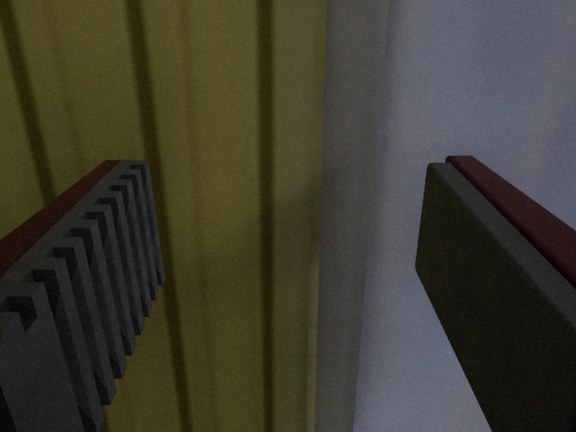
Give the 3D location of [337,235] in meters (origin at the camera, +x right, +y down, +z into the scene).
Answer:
(0.012, 0.005, 0.119)

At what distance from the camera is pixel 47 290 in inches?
1.60

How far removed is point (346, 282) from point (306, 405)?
0.041 m

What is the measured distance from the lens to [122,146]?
10.4 cm

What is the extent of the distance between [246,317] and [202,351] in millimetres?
17

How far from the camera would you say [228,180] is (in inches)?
4.24

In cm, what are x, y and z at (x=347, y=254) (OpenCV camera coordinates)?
(1.5, 1.0, 12.1)

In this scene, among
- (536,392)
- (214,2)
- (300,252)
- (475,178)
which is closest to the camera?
(536,392)

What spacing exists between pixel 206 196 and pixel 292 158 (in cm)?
2.2

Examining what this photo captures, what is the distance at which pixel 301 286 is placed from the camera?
0.120m

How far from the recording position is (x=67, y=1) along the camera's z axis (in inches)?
3.61

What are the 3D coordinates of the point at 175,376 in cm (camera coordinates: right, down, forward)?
(-3.2, 4.5, 13.2)

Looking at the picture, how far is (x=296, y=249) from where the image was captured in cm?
11.5

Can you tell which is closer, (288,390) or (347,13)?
(347,13)

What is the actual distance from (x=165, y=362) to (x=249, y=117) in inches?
2.87

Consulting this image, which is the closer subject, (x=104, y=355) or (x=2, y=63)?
(x=104, y=355)

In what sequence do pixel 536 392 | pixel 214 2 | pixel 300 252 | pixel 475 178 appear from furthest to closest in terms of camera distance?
pixel 300 252
pixel 214 2
pixel 475 178
pixel 536 392

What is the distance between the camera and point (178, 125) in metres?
0.102

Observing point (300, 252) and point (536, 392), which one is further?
point (300, 252)

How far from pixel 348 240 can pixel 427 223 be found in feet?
0.169

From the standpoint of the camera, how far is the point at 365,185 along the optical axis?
11.3cm

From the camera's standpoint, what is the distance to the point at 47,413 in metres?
0.038
